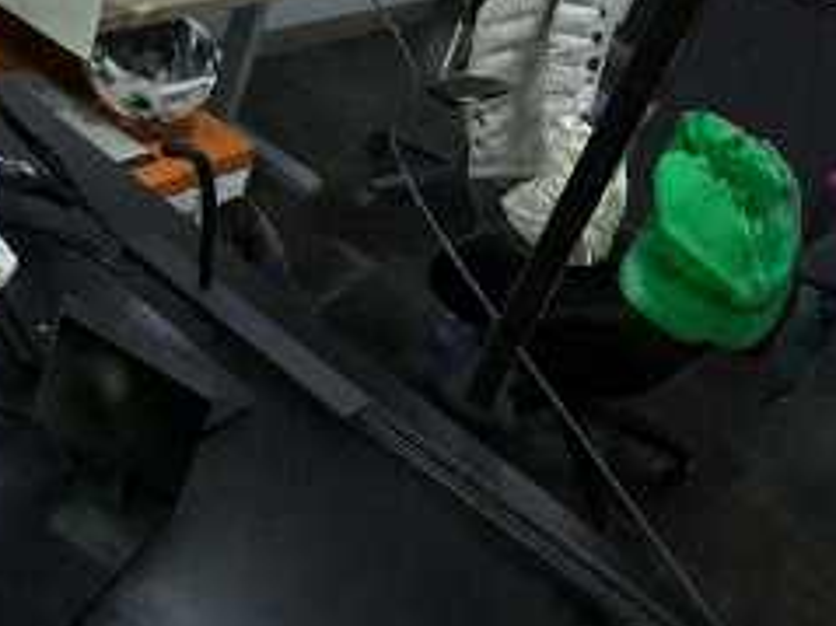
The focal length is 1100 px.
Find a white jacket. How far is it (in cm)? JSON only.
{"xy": [550, 54], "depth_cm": 226.7}
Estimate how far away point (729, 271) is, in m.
1.833
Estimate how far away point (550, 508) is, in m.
0.831
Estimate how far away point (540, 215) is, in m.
2.013
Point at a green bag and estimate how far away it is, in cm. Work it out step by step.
Position in the image: (690, 257)
Endpoints: (682, 342), (755, 139)
Apparent size = √((755 − 682)² + (342 − 139)²) = 216 px
True size ≈ 37.2 cm
Distance = focal length × true size ÷ apparent size = 1100 × 37.2 ÷ 216 = 189.4 cm
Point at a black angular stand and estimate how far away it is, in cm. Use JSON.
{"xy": [54, 557], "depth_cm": 63.3}
